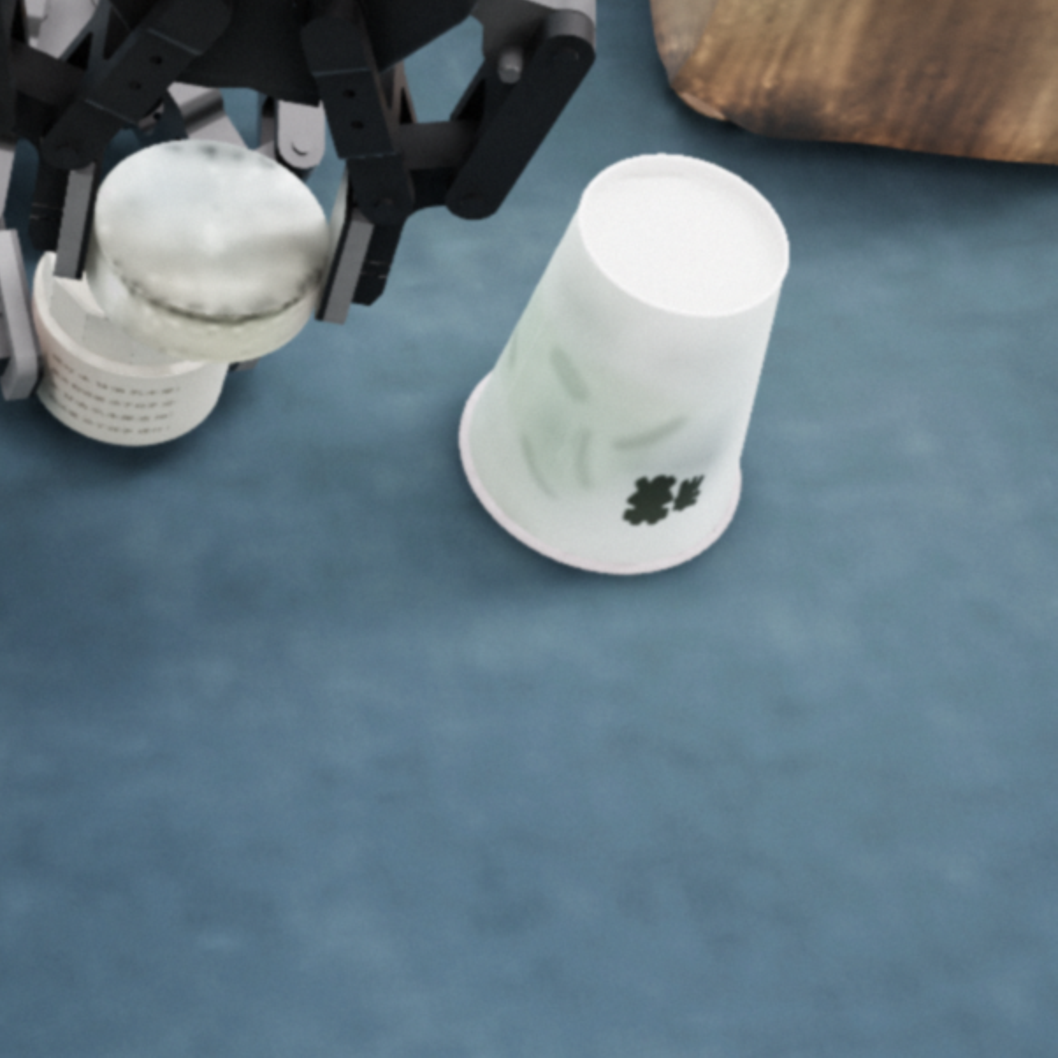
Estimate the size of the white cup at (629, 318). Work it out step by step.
Physical size ≈ 10.5 cm
Edges: (577, 567), (664, 154)
Apparent size = √((664 - 577)² + (567 - 154)²) = 422 px
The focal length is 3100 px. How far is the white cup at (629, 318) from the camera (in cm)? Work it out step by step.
Distance = focal length × physical size / apparent size = 3100 × 10.5 / 422 = 77.1 cm
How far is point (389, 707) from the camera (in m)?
0.735
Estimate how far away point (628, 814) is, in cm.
72.8
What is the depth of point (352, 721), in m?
0.731
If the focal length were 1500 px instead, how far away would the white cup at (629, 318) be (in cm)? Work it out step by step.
Distance = focal length × physical size / apparent size = 1500 × 10.5 / 422 = 37.3 cm
